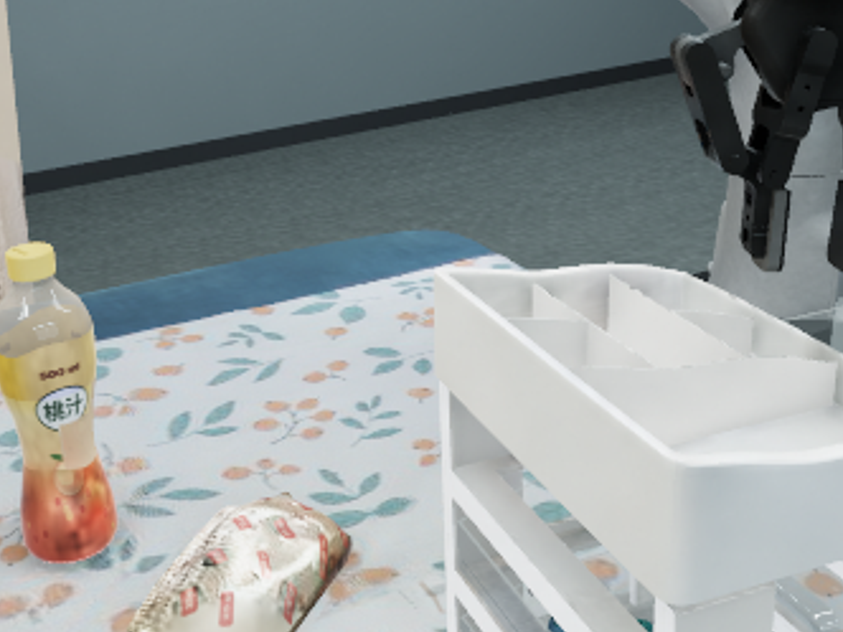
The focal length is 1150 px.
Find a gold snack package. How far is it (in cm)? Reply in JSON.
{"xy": [227, 579], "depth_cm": 69.9}
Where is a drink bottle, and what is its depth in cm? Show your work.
Location: (31, 364)
Endpoints: (33, 281), (73, 562)
Size in pixels = sqrt((73 - 33)^2 + (562 - 281)^2) = 284 px
Actual size: about 19.7 cm
Distance = focal length * actual size / size in pixels = 1150 * 19.7 / 284 = 79.8 cm
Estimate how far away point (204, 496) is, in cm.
85.9
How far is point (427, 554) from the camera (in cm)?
77.5
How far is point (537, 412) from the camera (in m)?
0.493
